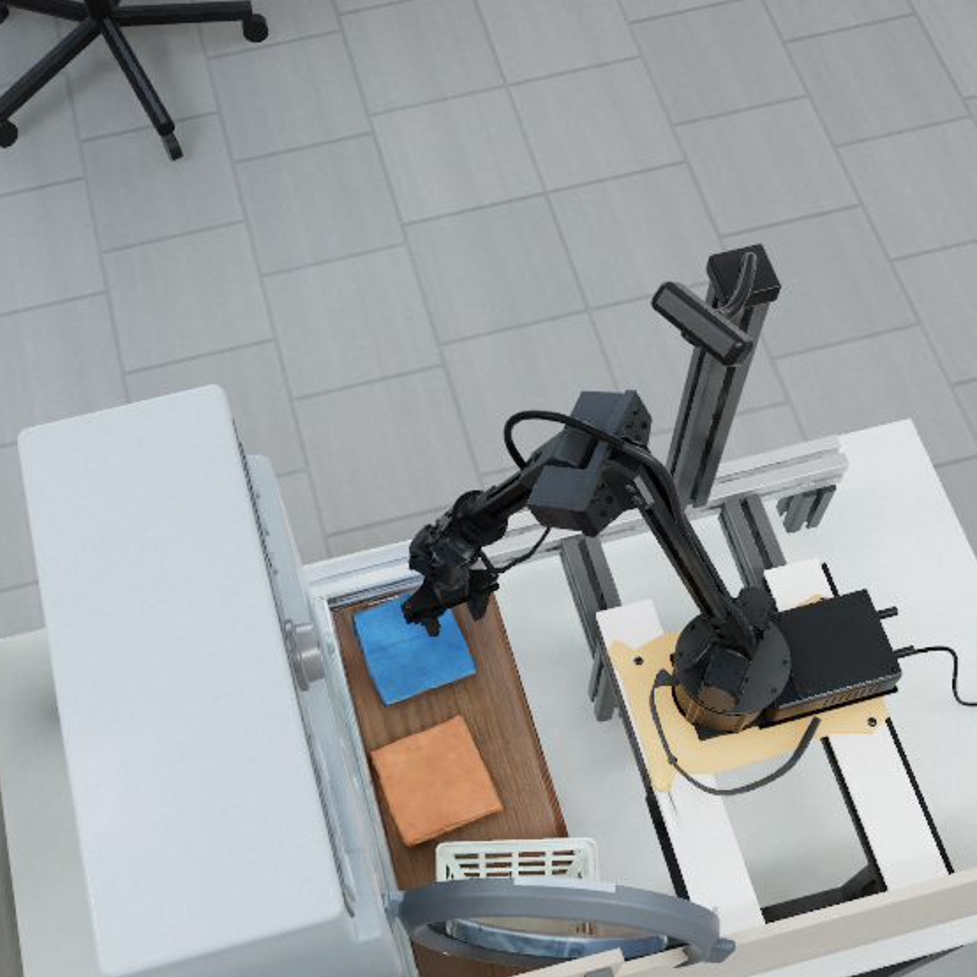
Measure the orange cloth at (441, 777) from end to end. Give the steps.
Physical span: about 10.1 cm
Opposite edges: (386, 801), (481, 761)
Span in the image = sqrt((481 - 386)^2 + (801 - 761)^2) = 103 px
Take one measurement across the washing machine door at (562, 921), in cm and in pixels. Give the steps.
Physical span: about 23.3 cm
Opposite edges: (400, 921), (719, 921)
Span in the image = 719 - 400 = 319 px
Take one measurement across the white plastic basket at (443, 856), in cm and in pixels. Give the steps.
Physical span: about 14.8 cm
Opposite edges: (436, 859), (597, 859)
Span in the image = 597 - 436 = 161 px
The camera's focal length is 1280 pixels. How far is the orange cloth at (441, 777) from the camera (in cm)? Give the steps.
Distance = focal length * physical span / span in the image = 1280 * 10.1 / 103 = 125.5 cm
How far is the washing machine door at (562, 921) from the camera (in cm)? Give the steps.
Distance = focal length * physical span / span in the image = 1280 * 23.3 / 319 = 93.5 cm
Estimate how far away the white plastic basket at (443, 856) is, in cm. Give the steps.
Distance = focal length * physical span / span in the image = 1280 * 14.8 / 161 = 117.7 cm
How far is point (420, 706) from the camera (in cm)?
128.7
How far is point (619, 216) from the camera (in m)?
2.605
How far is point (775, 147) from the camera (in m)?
2.663
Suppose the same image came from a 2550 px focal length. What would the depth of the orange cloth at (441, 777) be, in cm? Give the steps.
Distance = focal length * physical span / span in the image = 2550 * 10.1 / 103 = 250.0 cm
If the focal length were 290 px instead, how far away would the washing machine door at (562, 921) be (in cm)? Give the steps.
Distance = focal length * physical span / span in the image = 290 * 23.3 / 319 = 21.2 cm
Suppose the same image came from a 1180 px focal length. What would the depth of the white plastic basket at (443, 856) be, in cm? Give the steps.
Distance = focal length * physical span / span in the image = 1180 * 14.8 / 161 = 108.5 cm
